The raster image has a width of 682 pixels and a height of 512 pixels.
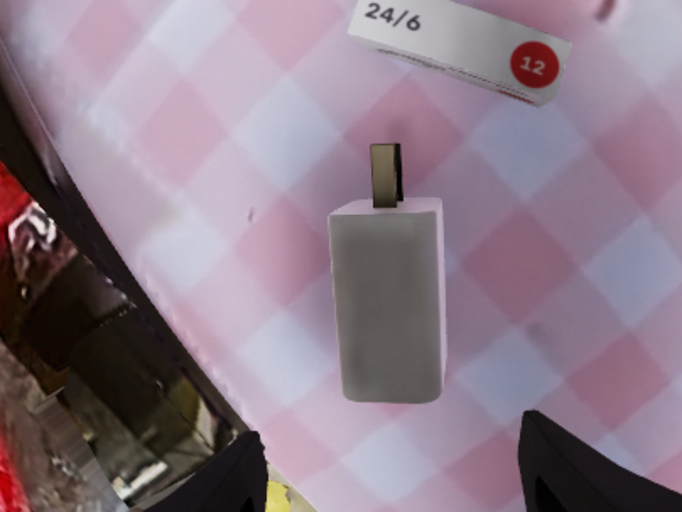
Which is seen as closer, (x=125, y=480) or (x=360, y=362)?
(x=360, y=362)

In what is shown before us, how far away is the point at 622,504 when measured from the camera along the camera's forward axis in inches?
2.36

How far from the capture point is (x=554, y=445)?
8.4 centimetres

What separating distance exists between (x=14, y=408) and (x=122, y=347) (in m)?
0.041

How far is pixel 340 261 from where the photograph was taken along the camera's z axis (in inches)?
4.95

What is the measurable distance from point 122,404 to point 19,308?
0.049 meters

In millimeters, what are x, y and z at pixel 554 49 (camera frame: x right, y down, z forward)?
(49, -48, 110)

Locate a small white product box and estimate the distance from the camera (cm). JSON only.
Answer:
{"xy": [493, 58], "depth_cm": 11.4}

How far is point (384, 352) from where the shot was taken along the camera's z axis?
0.419ft

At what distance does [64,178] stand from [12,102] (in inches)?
1.49

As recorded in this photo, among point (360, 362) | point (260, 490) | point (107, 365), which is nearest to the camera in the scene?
point (260, 490)

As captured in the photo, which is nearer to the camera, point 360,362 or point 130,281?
point 360,362

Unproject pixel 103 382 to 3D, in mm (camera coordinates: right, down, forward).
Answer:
(-81, 44, 167)

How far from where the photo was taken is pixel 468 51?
0.376ft

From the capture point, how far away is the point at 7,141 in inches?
6.30

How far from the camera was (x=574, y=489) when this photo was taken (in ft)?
0.241

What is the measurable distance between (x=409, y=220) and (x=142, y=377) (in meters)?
0.102

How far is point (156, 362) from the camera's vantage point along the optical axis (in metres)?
0.167
